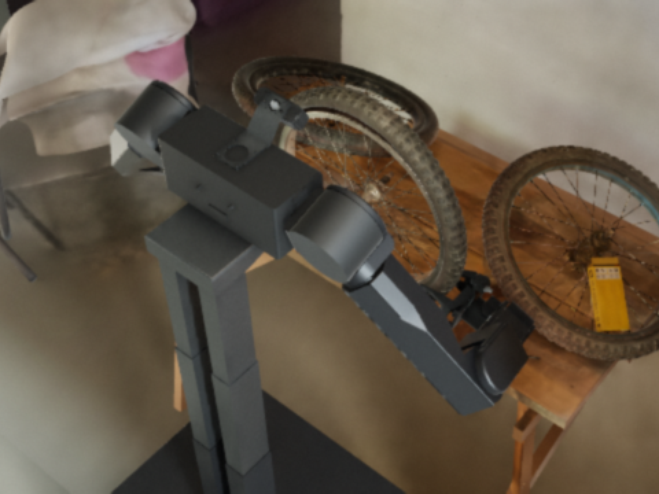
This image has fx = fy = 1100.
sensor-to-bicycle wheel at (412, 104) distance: 9 ft
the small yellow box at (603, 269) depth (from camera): 7 ft
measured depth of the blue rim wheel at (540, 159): 8 ft
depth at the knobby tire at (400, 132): 6 ft
